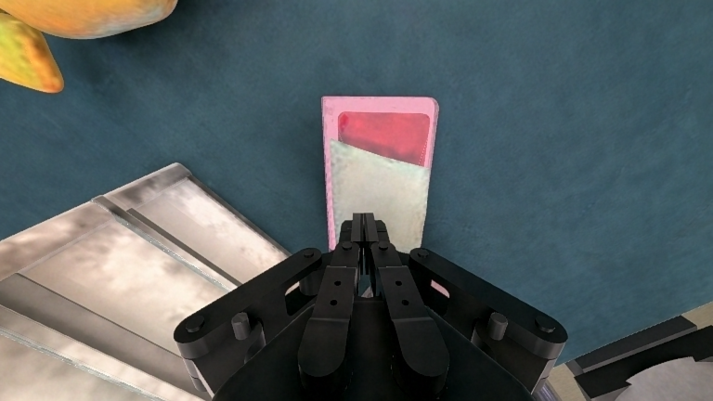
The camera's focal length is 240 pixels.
The end effector reaches pixel (585, 92) with its fingertips after moving 0.17 meters right, 0.08 meters up and 0.06 meters forward.
From the fingertips, the nearer of pixel (53, 210) and pixel (546, 209) is pixel (546, 209).
